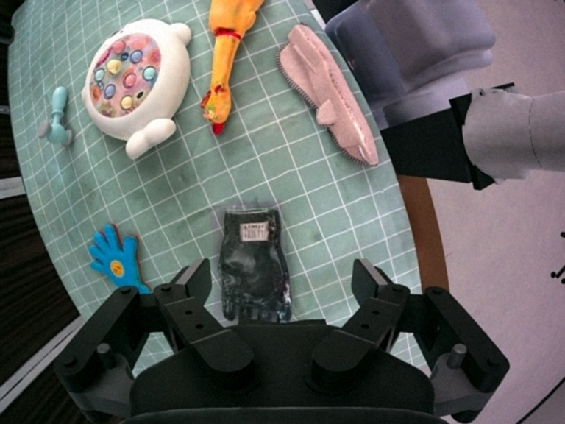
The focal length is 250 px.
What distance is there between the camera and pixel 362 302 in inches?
4.81

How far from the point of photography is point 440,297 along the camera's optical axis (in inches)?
3.41

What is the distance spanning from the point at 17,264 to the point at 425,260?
1.50 metres

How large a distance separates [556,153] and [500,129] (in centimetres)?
10.4

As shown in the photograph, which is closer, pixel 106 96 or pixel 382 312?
pixel 382 312

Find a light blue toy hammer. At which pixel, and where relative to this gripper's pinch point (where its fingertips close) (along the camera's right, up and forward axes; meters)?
(54, 132), offset (-0.402, 0.177, 0.144)

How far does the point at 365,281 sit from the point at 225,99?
30.2 centimetres

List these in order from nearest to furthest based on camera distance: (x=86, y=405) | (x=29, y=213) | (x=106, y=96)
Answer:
(x=86, y=405)
(x=106, y=96)
(x=29, y=213)

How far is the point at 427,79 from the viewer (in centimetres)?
43.0

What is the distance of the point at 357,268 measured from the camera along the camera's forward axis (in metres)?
0.14

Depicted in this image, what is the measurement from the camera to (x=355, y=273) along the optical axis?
0.14 m

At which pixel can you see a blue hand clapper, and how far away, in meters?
(121, 264), 0.373 meters

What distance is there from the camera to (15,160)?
0.51 meters

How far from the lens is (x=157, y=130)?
299 millimetres

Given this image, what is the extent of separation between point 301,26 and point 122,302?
37.3 cm

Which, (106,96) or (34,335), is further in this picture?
(34,335)

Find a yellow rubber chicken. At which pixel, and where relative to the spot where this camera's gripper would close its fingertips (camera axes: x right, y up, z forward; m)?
(224, 19), offset (-0.082, 0.306, 0.123)

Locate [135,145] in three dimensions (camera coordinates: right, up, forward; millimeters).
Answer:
(-207, 94, 303)

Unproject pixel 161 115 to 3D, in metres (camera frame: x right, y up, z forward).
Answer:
(-0.175, 0.139, 0.315)

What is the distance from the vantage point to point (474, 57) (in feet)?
1.17
